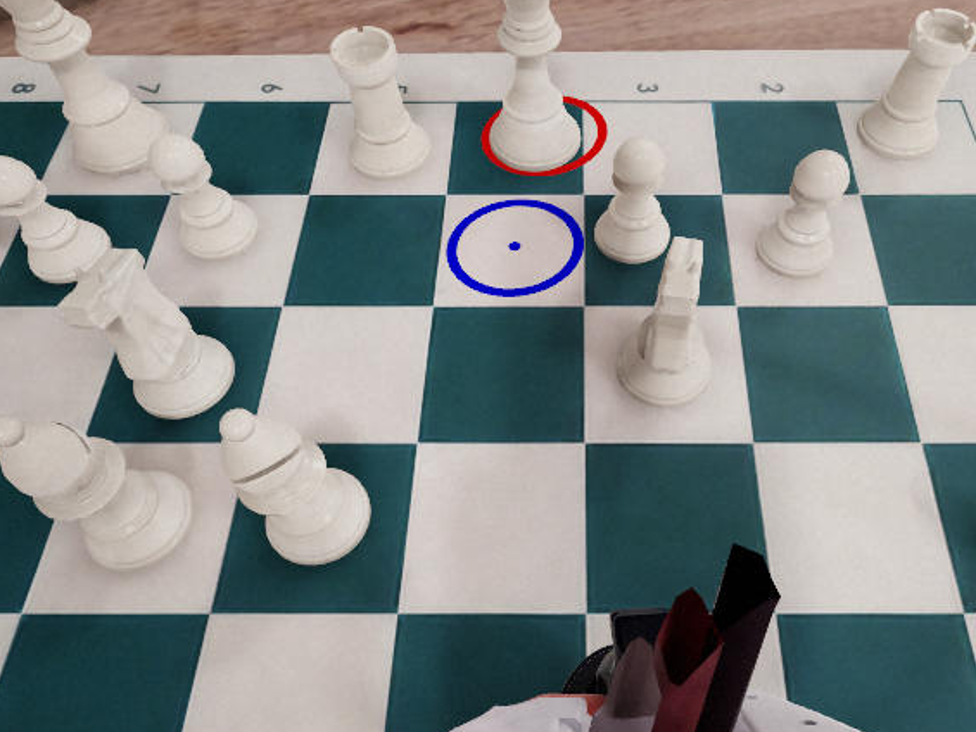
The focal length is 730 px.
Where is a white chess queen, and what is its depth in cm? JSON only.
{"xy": [527, 130], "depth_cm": 20.1}
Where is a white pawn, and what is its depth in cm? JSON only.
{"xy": [645, 233], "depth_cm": 18.7}
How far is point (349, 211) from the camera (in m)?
0.201
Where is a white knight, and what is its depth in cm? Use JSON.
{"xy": [168, 378], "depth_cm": 16.1}
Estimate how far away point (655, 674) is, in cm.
1.7
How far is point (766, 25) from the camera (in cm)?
24.5
